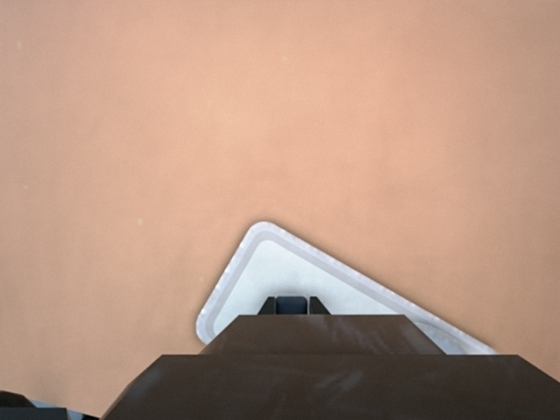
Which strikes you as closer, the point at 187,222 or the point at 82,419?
the point at 187,222

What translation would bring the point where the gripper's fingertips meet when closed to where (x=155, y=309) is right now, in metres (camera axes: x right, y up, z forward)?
(-0.087, -0.011, 0.024)

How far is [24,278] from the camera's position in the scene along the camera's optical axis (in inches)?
6.76

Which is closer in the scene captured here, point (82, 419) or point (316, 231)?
point (316, 231)

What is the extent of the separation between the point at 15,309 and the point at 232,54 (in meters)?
0.226

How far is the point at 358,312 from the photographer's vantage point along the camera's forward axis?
0.524 feet

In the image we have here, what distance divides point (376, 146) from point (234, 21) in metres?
0.141

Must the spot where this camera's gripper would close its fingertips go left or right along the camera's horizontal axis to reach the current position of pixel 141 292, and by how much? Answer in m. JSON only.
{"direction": "left", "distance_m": 0.096}

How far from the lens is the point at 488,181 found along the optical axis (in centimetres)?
18.0

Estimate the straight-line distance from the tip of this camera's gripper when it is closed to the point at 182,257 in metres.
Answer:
0.079

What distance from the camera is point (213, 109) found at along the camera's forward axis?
0.186 meters

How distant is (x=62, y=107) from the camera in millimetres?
186

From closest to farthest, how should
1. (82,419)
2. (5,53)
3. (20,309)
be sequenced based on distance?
(20,309), (5,53), (82,419)

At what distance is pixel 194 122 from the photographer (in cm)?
18.5

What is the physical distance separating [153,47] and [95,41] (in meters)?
0.044

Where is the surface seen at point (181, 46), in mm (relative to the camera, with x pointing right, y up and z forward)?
(-72, 121, 192)

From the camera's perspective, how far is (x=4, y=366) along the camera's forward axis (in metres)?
0.165

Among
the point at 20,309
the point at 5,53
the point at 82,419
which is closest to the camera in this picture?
the point at 20,309

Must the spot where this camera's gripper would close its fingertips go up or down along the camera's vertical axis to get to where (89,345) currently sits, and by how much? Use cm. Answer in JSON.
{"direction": "down", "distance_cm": 3.3}

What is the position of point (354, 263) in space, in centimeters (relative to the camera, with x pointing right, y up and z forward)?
(5.0, -3.5, 17.3)

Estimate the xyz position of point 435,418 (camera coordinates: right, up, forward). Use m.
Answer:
(0.011, -0.015, 0.018)

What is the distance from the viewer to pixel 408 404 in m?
0.019

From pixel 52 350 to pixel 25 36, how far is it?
22.4 cm

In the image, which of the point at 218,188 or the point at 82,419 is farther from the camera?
the point at 82,419

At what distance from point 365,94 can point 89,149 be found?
0.199m

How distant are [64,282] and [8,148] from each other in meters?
0.103

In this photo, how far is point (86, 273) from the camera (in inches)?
6.78
